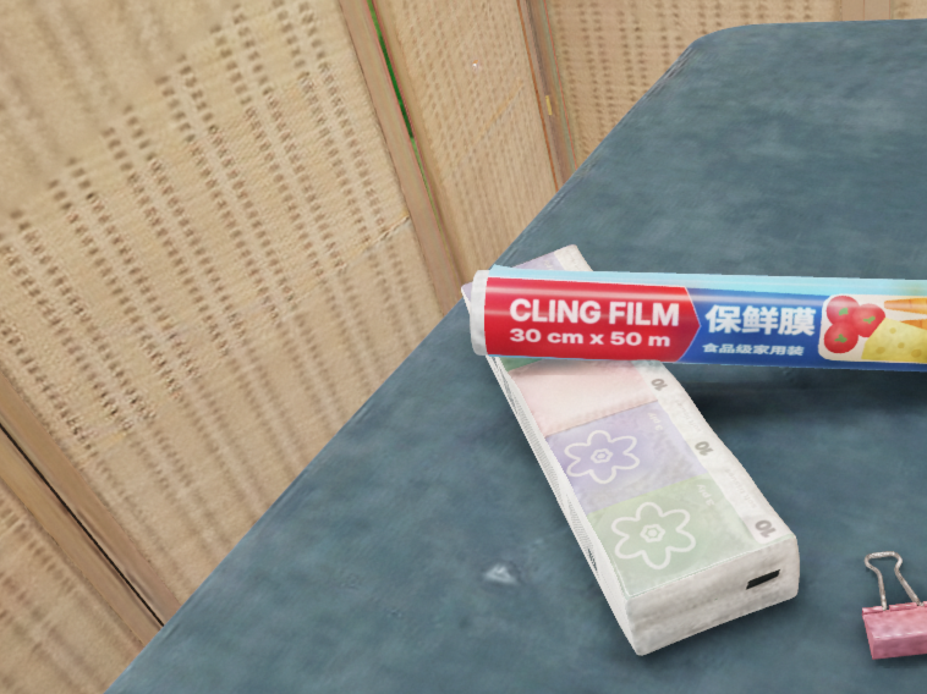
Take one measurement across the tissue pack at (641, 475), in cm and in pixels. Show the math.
Actual span ≈ 8.2 cm
Edges: (563, 514), (719, 437)
Span in the image = √((719 − 563)² + (514 − 437)²) = 174 px
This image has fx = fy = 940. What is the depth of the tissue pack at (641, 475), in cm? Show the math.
Depth = focal length × actual span ÷ span in the image = 940 × 8.2 ÷ 174 = 44.3 cm
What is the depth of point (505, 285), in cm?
46.4
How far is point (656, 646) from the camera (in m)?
0.394
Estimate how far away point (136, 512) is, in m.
1.006
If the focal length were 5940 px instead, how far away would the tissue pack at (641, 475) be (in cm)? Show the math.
Depth = focal length × actual span ÷ span in the image = 5940 × 8.2 ÷ 174 = 279.9 cm
